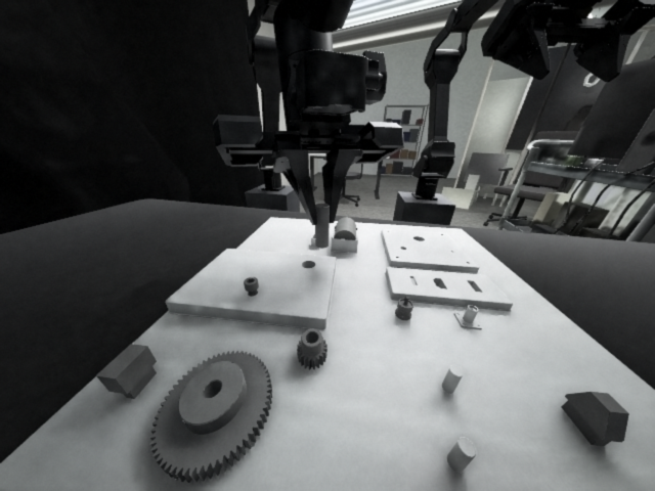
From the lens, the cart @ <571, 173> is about 910 millimetres away.
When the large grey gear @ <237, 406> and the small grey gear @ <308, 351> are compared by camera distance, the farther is the small grey gear.
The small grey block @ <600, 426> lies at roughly 110 millimetres from the camera.
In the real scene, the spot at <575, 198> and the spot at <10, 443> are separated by 1878 millimetres, point to point.
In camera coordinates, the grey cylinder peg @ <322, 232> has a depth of 228 millimetres.
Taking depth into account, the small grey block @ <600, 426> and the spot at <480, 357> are 57 millimetres apart.
